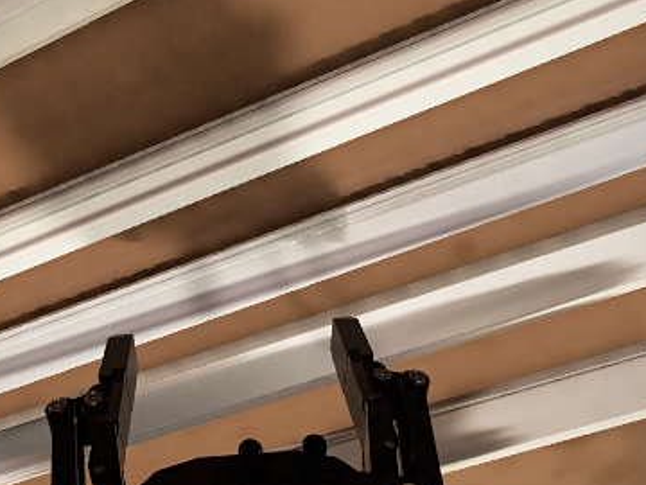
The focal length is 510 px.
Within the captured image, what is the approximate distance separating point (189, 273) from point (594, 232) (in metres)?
0.195

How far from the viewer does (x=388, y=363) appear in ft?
0.909

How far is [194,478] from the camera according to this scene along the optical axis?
0.404 ft

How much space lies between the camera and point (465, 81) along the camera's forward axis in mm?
209

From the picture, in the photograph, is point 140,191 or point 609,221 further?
point 609,221

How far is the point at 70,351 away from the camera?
23.5 cm

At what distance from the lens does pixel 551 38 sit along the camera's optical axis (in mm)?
206

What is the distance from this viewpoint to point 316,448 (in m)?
0.129

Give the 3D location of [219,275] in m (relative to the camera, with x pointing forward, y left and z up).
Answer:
(0.234, 0.048, -0.015)

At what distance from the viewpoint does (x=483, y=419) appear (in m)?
0.321

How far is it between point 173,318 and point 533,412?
21.1cm

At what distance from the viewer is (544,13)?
0.639 feet

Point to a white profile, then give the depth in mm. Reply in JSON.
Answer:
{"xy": [410, 209], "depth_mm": 236}

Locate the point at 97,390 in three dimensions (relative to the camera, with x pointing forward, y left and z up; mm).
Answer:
(145, 66, -43)

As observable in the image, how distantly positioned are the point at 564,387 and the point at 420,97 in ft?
0.665

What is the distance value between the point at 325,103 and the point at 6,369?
0.646 feet

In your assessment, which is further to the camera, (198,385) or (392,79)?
(198,385)

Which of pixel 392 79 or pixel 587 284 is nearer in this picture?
pixel 392 79
